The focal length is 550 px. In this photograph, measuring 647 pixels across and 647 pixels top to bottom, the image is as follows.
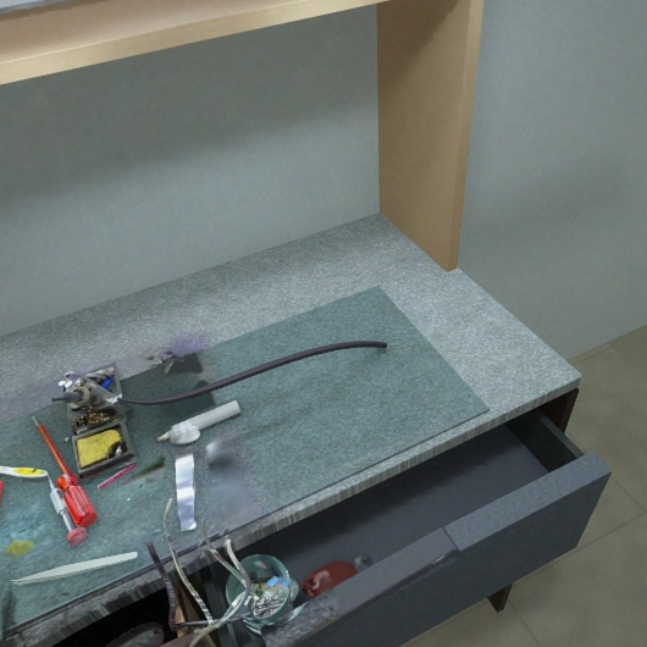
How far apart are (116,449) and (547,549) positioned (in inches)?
23.23

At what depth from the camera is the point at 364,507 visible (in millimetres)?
783

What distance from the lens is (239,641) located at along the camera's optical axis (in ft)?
2.187

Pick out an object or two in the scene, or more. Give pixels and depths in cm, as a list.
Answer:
- red handled screwdriver (87, 516): 60.5 cm
- yellow sponge (97, 444): 67.5 cm
- metal tweezers (70, 571): 57.2 cm
- soldering iron stand (95, 413): 68.9 cm

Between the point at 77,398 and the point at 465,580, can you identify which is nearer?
the point at 77,398

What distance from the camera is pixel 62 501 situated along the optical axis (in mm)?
628

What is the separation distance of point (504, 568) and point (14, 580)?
58.5 cm

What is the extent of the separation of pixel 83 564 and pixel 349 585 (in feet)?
0.931

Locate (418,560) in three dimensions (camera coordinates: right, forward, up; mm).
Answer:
(106, 627, -267)

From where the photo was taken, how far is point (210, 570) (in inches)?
25.92

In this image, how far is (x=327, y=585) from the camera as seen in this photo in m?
0.696

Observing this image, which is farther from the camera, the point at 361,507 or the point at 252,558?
the point at 361,507

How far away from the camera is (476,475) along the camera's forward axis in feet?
2.646

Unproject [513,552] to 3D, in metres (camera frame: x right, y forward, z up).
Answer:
(0.242, 0.714, -0.292)

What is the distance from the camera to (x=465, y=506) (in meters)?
0.773

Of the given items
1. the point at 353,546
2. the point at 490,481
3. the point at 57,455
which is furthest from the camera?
the point at 490,481

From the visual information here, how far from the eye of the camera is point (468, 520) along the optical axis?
0.657 m

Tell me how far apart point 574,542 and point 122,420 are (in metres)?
0.652
